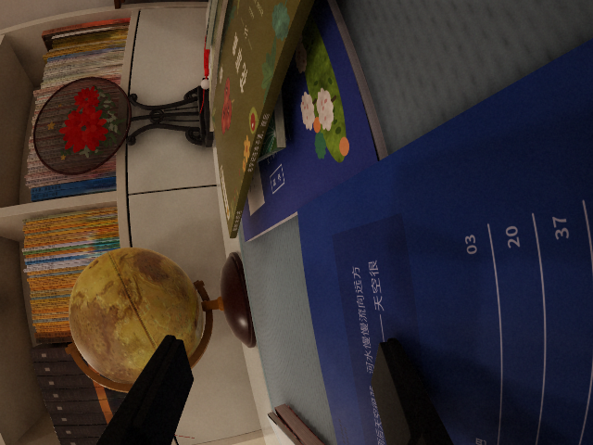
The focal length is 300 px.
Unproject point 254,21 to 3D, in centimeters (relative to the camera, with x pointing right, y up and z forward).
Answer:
(-2.7, 12.9, 16.0)

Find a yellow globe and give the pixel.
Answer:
[116,286]

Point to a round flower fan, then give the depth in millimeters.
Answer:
[82, 133], 457 millimeters

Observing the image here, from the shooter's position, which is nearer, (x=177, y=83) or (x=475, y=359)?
(x=475, y=359)

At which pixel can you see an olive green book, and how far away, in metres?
(250, 55), 0.168 metres

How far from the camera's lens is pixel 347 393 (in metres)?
0.13

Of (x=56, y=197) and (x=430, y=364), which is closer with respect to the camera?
(x=430, y=364)

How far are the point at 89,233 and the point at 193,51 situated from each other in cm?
47.2

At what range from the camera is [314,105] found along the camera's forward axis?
14.1 cm

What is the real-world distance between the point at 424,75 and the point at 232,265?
37.0 cm

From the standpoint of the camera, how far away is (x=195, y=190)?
55.2cm

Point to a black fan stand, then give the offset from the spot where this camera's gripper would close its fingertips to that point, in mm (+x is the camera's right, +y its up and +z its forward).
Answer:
(204,132), offset (-173, 229, 441)

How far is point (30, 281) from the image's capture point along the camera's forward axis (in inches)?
16.27

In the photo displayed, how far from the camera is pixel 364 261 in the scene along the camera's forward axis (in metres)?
0.11

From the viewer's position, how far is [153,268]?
34.7 cm

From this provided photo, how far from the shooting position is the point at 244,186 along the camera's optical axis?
0.655 ft

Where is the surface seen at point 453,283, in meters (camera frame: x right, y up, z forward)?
(0.043, -0.017, 0.073)

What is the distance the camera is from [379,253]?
10.4 cm

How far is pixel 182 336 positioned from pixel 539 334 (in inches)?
14.57

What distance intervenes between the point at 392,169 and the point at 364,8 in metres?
0.07

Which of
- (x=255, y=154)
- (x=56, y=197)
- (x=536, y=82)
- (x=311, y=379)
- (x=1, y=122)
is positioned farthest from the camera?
(x=1, y=122)
